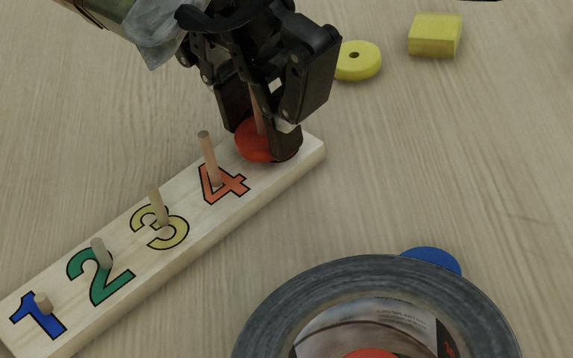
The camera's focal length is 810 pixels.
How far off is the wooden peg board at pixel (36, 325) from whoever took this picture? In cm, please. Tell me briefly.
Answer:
43.6 cm or so.
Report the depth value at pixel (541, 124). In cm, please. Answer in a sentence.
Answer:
It's 50.3 cm away.
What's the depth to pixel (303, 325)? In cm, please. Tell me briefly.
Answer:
Close to 36.7 cm.
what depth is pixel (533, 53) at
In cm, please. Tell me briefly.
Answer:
55.3 cm from the camera.
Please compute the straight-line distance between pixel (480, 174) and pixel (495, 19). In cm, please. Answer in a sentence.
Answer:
It's about 15.8 cm.
